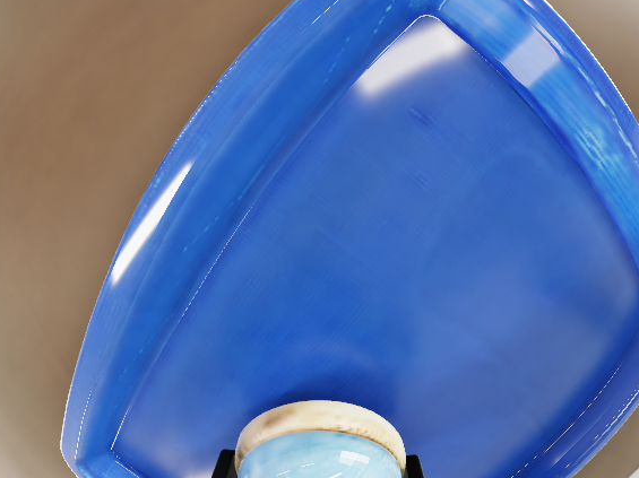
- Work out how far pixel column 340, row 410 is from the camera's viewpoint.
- Around 9.2 centimetres.
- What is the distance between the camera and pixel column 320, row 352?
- Around 11.2 centimetres.
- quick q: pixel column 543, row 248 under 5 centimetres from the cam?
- No.
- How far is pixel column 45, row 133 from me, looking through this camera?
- Around 10.0 centimetres.
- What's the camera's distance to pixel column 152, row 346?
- Around 11.0 centimetres.
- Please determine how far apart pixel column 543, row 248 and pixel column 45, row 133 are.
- Around 22.7 centimetres.
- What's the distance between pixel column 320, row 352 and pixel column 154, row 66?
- Around 12.9 centimetres.
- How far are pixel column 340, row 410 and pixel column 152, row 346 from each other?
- Around 7.9 centimetres.
